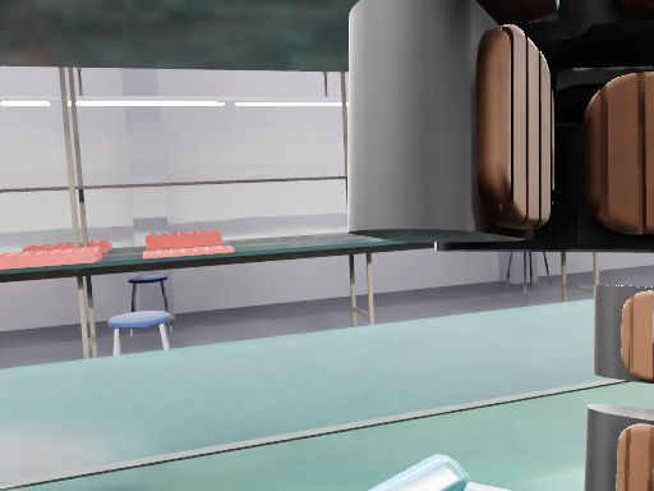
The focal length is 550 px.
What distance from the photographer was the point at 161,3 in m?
0.445

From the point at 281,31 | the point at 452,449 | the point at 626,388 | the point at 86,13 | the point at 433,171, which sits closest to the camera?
the point at 433,171

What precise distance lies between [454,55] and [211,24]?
509 millimetres

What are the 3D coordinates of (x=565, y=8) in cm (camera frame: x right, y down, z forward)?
(2.8, -2.7, 6.4)

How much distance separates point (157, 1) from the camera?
0.442 metres

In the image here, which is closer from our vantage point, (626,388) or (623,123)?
(623,123)

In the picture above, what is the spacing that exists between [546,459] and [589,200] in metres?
0.617

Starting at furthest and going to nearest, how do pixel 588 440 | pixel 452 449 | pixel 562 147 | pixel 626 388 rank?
pixel 626 388, pixel 452 449, pixel 588 440, pixel 562 147

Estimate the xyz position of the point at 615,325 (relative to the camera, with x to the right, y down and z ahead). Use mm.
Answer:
(60, 17, 116)

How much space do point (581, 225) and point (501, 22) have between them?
0.024m

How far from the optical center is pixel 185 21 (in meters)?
0.490

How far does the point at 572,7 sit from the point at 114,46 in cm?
57.4

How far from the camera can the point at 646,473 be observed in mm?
106

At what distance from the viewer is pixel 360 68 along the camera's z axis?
4.6cm

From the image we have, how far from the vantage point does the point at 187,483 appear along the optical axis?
581 mm

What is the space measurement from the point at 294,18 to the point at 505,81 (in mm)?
493

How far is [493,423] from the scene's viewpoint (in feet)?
2.273

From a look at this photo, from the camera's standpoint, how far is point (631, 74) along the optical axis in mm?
60

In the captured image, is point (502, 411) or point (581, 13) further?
point (502, 411)

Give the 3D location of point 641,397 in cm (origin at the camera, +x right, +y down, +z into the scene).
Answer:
(42.9, 20.6, 75.6)

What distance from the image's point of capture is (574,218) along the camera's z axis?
0.063m
